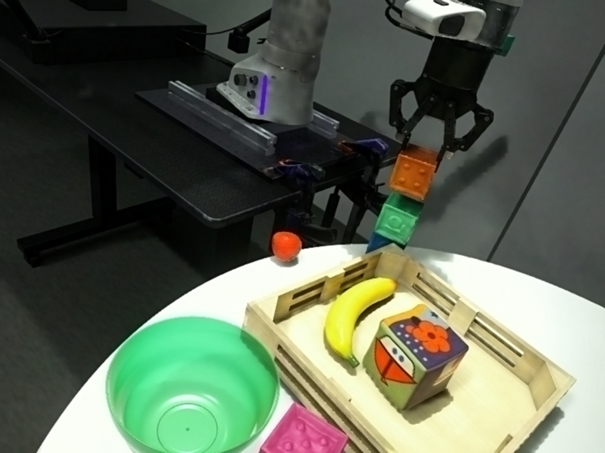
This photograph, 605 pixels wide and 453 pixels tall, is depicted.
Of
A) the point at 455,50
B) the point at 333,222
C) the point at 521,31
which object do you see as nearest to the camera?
the point at 455,50

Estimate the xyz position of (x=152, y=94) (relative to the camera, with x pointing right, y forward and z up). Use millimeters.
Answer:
(-343, 1122, 302)

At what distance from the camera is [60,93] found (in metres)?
1.062

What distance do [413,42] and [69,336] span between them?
1.520 metres

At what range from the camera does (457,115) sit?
642 millimetres

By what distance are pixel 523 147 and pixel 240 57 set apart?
1.409 meters

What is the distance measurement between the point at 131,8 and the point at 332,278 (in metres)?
1.215

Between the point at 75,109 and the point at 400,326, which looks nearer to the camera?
the point at 400,326

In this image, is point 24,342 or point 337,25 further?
point 337,25

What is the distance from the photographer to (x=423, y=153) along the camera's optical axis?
70.2cm

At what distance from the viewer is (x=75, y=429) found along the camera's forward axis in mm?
462

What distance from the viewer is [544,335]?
0.739 metres

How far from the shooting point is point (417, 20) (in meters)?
0.555

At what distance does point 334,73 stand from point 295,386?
1.736 m

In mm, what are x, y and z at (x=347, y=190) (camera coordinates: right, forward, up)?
(98, 1060, 77)

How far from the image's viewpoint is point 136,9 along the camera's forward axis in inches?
57.49

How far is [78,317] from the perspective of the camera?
1.502 m
